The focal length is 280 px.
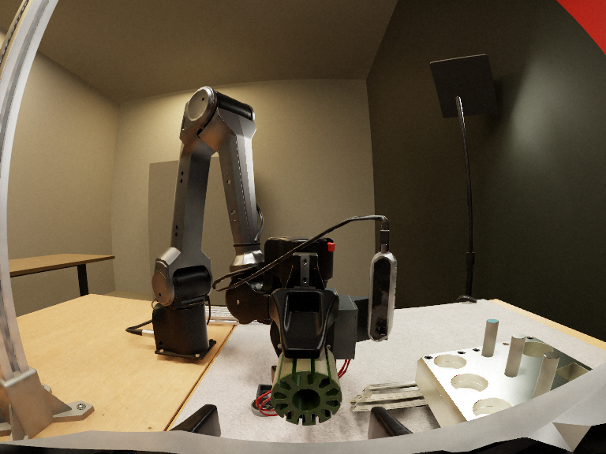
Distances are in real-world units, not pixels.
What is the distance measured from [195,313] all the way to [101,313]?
427mm

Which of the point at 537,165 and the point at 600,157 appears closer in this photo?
the point at 600,157

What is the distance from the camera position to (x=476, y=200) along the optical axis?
4.185 ft

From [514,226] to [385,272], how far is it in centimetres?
110.6

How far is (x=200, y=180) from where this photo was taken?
0.425 meters

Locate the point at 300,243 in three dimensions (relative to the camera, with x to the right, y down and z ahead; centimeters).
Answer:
(-0.3, 1.7, 29.1)

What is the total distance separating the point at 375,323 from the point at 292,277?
0.093m

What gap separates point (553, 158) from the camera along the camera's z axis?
2.322ft

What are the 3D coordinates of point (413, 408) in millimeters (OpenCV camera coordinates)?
(134, 219, 274)

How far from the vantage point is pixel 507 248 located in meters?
1.021

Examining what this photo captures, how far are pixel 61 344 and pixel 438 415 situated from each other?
2.115 ft

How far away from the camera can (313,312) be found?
8.39 inches

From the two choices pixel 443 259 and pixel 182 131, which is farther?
pixel 443 259

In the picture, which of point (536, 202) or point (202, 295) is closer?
point (202, 295)

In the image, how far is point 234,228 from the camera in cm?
35.5

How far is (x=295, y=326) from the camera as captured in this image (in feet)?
0.601

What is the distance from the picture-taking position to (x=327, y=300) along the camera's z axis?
0.670ft
